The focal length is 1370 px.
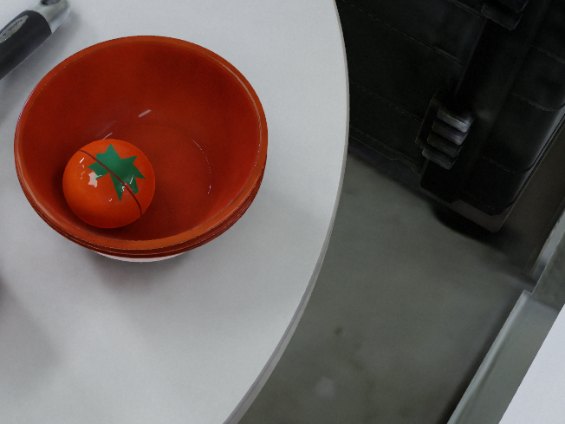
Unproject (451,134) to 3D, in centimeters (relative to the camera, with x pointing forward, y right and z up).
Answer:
(163.7, 20.2, 9.2)

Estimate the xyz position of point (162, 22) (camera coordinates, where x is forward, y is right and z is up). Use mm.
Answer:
(1015, -89, 140)

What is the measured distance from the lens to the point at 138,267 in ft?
2.967

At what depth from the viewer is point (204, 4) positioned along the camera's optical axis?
102.8cm

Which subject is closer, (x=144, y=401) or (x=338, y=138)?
(x=144, y=401)

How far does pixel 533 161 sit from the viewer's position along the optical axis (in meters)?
1.679

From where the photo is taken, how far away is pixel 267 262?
916mm

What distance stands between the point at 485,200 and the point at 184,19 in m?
0.816

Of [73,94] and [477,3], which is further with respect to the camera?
[477,3]

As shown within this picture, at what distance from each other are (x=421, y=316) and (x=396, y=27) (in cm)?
37.5

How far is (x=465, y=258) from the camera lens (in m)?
1.788

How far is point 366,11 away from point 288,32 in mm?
601

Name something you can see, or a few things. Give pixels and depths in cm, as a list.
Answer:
- toy tomato [121,184]: 86.5 cm

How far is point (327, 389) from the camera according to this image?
5.483 feet

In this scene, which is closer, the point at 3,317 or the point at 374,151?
the point at 3,317

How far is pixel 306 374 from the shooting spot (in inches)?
66.12

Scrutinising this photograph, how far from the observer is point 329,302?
1.735 meters

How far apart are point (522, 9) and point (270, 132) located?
551 mm
